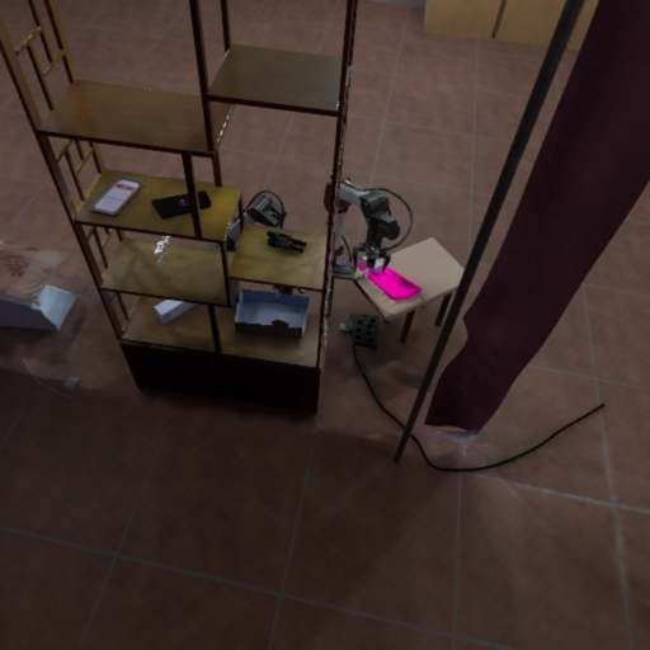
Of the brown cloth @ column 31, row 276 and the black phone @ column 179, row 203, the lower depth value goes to the black phone.
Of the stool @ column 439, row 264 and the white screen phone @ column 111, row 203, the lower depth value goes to the white screen phone.
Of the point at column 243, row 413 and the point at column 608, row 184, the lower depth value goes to the point at column 608, row 184.
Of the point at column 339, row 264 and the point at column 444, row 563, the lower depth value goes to the point at column 444, row 563.
